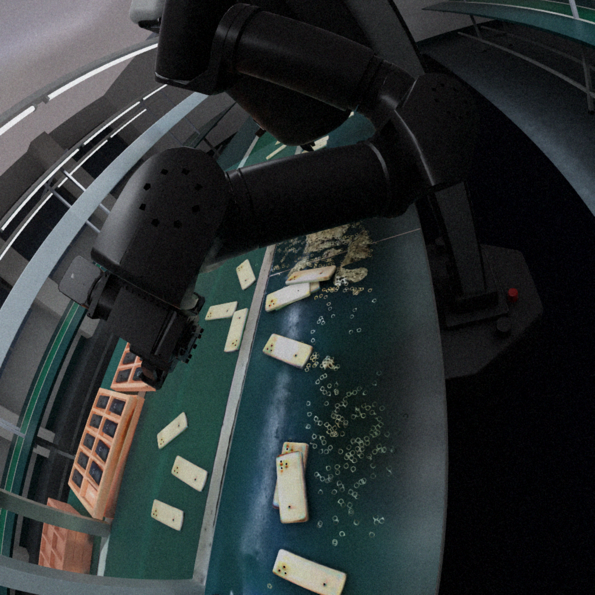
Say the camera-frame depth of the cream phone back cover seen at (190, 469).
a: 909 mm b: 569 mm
b
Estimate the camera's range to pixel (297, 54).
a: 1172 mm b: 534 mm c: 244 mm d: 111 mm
c
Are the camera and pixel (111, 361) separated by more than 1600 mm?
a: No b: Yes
a
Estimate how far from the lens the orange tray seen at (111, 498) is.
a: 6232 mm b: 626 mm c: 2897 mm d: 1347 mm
b
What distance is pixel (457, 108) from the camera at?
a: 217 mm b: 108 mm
a
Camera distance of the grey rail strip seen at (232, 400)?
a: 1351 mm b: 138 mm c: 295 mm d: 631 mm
d
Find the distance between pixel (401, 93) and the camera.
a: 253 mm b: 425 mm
a
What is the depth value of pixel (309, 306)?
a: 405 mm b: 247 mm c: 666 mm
c
